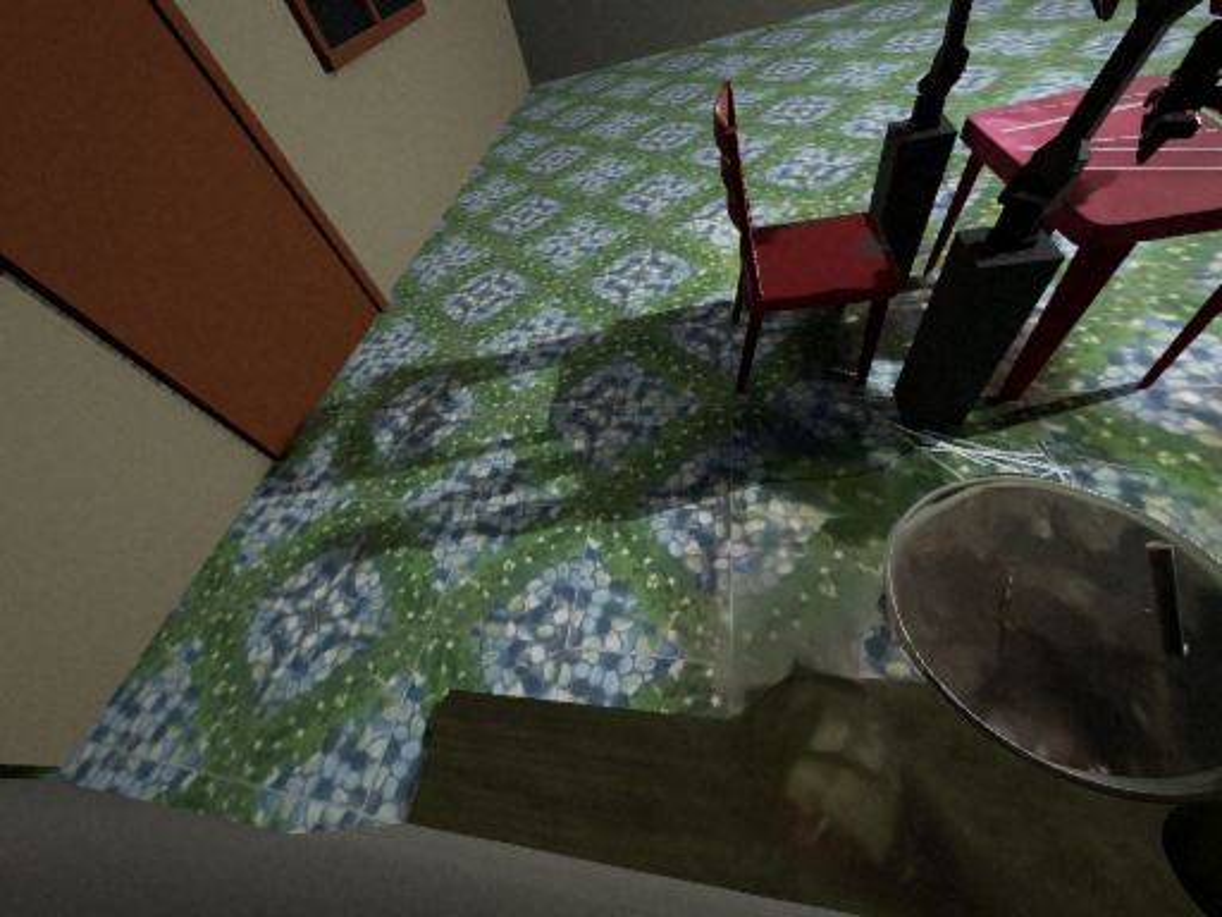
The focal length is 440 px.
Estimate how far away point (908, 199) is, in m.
1.342
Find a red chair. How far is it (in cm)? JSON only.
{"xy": [831, 251], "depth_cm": 124.4}
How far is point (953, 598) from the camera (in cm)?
86.7
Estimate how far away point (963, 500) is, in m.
0.960
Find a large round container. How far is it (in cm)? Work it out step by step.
Location: (1041, 593)
Opposite edges: (1052, 480), (1052, 773)
Span in the image = 773 - 480 = 293 px
Physical span ~ 55.8 cm
Distance = focal length * physical span / span in the image = 440 * 55.8 / 293 = 83.8 cm
